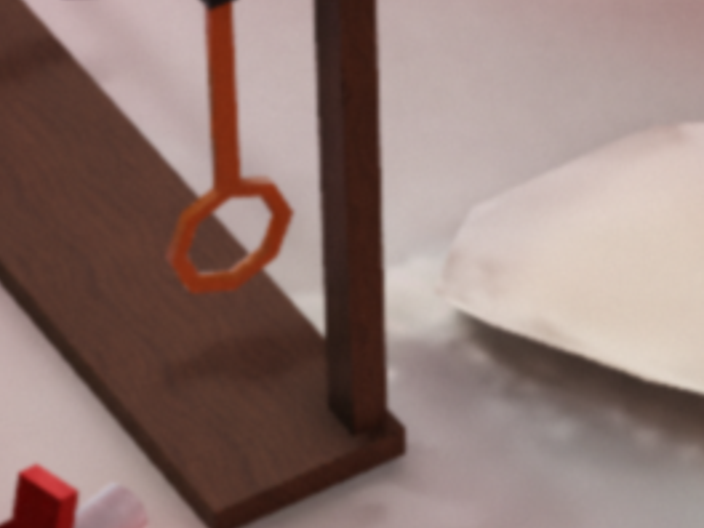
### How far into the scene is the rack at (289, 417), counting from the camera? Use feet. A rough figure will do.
8

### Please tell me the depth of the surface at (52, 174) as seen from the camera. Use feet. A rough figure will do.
9

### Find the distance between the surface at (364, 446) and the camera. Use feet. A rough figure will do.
8

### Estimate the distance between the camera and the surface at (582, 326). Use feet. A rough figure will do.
9

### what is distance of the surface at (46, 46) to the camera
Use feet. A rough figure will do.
9

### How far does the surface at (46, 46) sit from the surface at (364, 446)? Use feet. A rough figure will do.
1

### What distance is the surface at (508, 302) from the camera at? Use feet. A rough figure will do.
9

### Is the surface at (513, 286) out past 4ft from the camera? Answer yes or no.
Yes

